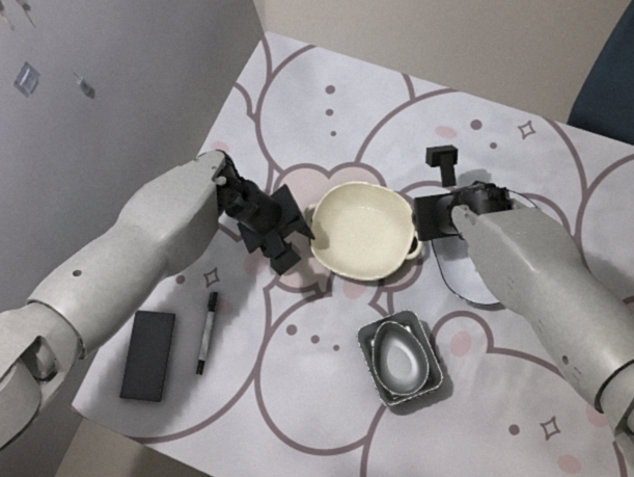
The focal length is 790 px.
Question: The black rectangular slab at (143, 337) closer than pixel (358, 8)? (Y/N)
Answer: Y

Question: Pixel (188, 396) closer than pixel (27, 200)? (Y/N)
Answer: Y

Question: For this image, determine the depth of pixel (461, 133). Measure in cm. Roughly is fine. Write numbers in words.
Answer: one hundred thirty-nine centimetres

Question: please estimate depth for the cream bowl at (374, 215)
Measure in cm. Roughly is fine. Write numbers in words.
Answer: one hundred thirty-six centimetres

